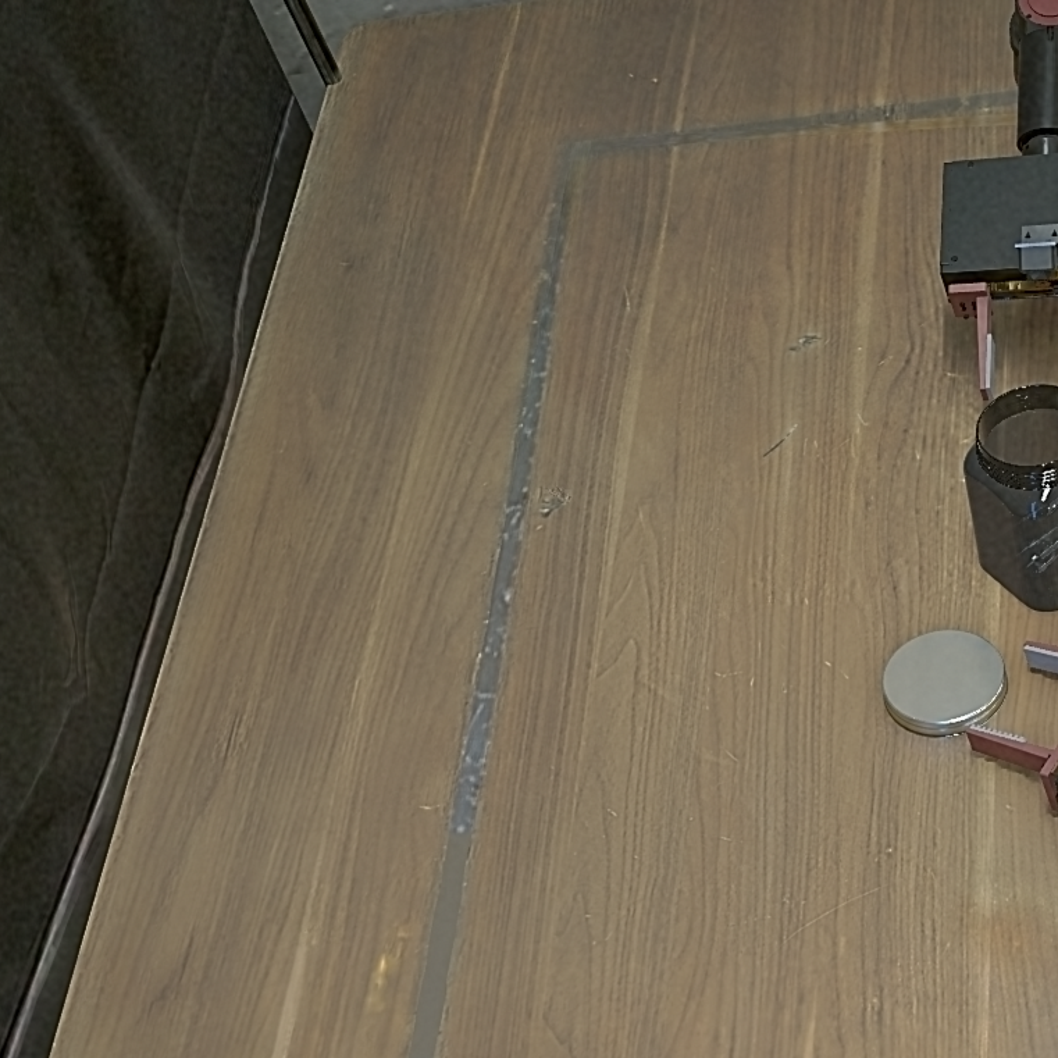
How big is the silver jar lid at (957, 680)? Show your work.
Real size ≈ 8.3 cm
Endpoints: (883, 695), (1006, 671)
Size in the image = √((1006 − 883)² + (695 − 671)²) = 125 px
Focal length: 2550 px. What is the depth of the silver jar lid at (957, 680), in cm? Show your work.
Depth = focal length × real size ÷ size in the image = 2550 × 8.3 ÷ 125 = 169.3 cm
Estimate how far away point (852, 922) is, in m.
1.604
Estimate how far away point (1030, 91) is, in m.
1.790
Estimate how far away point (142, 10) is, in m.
2.047
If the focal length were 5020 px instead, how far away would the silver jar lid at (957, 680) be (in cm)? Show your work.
Depth = focal length × real size ÷ size in the image = 5020 × 8.3 ÷ 125 = 333.3 cm
